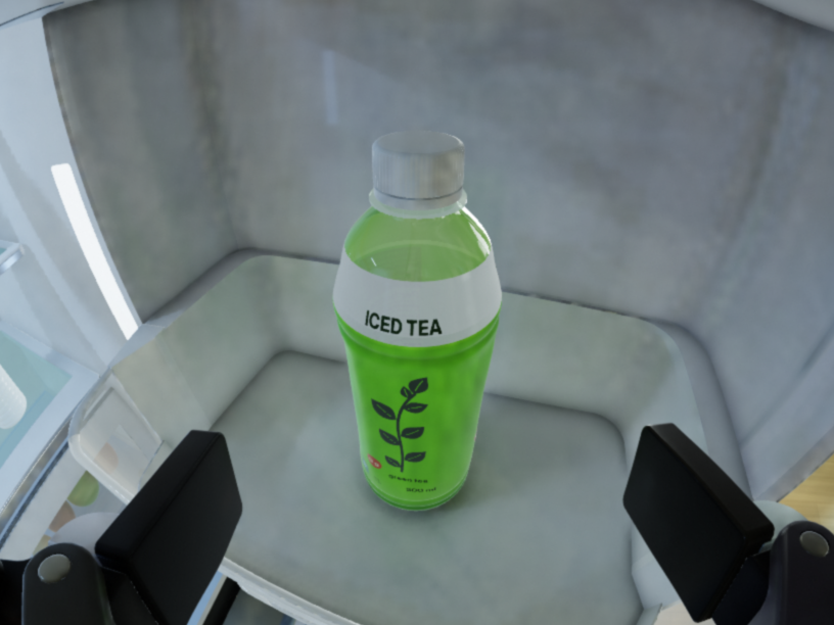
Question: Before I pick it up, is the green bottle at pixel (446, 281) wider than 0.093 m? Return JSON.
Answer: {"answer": false}

